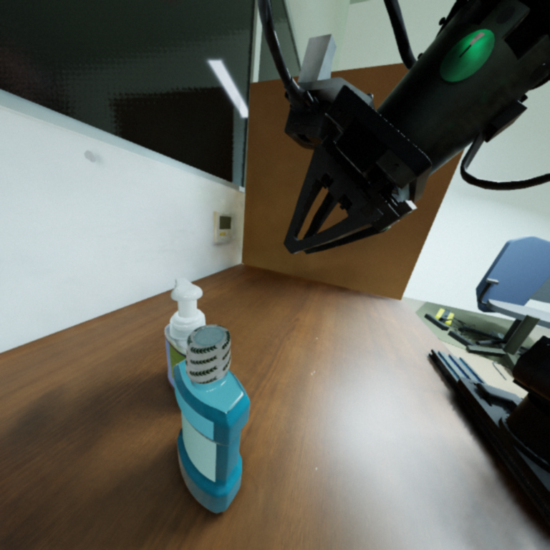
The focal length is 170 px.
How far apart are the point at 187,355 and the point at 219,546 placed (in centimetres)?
17.2

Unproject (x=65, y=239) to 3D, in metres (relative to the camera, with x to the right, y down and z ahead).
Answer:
(-0.390, -0.066, 0.316)

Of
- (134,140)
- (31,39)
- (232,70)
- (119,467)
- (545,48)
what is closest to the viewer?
(545,48)

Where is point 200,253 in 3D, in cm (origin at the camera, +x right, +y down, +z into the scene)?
(-28.3, -8.4, 64.7)

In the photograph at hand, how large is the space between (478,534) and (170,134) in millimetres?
881

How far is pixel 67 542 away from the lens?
13.5 cm

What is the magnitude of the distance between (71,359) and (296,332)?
0.42 metres

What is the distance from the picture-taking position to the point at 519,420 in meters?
0.22

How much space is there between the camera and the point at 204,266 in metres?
0.68

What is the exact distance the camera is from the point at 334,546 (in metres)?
0.15

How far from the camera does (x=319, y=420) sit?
0.797 feet

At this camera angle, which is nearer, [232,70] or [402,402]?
[402,402]

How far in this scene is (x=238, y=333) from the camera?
1.299 ft

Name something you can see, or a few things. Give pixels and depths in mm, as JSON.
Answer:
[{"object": "teal mouthwash bottle", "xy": [219, 409], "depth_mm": 120}]

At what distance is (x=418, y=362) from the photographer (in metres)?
0.38

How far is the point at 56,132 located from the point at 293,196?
0.67m

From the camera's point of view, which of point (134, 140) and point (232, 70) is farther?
point (232, 70)

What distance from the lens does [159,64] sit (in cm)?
42.2
